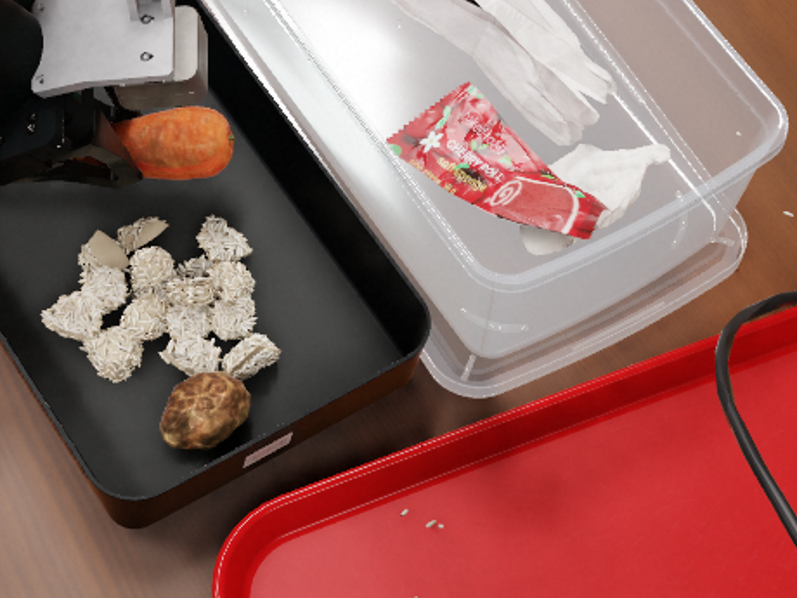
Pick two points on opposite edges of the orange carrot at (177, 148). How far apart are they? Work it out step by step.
Physical size ≈ 3.6 cm
Endpoints: (168, 109), (184, 180)
Apparent size = √((184 - 168)² + (180 - 109)²) = 73 px
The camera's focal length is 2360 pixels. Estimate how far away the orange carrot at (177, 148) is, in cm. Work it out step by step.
Depth = focal length × physical size / apparent size = 2360 × 3.6 / 73 = 116.4 cm
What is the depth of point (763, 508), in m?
1.160
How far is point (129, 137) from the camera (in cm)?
118.7
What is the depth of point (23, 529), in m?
1.120
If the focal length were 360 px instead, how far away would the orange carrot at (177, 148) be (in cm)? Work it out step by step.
Depth = focal length × physical size / apparent size = 360 × 3.6 / 73 = 17.8 cm
